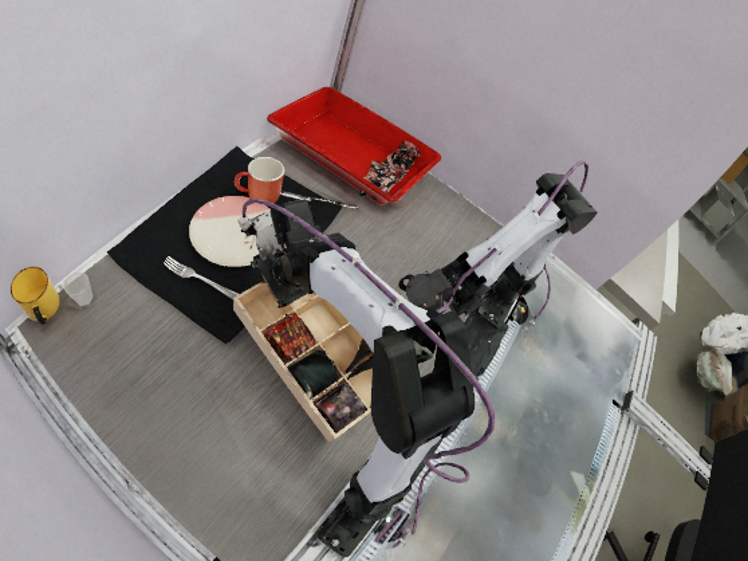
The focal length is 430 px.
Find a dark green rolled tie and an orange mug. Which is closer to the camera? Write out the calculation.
Dark green rolled tie: pixel (323, 372), depth ≈ 72.6 cm
Orange mug: pixel (266, 189), depth ≈ 97.5 cm
Compare the depths: 72.6 < 97.5
Closer to the camera: dark green rolled tie
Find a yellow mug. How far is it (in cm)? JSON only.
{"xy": [38, 305], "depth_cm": 71.1}
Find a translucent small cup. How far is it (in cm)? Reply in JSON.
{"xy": [79, 285], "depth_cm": 80.2}
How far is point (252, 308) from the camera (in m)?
0.82
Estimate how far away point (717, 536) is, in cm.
30.8
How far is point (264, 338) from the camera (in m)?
0.74
